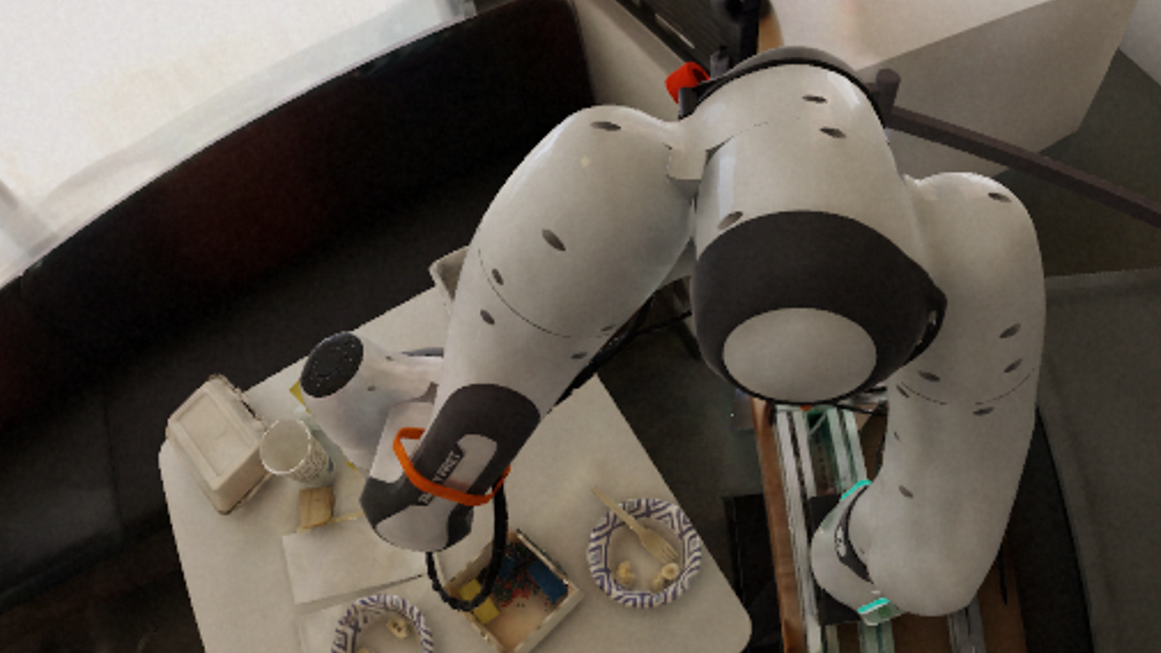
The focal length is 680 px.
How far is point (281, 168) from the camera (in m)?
1.421
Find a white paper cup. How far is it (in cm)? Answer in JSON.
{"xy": [277, 454], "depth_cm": 97.9}
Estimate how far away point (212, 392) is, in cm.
105.4
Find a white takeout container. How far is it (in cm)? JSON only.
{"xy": [221, 426], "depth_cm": 102.0}
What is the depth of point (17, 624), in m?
1.577
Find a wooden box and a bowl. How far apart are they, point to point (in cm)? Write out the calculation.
Wooden box: at (516, 640), depth ≈ 86.8 cm
Bowl: at (658, 516), depth ≈ 91.3 cm
Difference across the image ≈ 25.5 cm
Depth difference = 91.3 − 86.8 = 4.5 cm
Distance = √(difference across the image² + depth difference²) = √(25.5² + 4.5²) = 25.9 cm
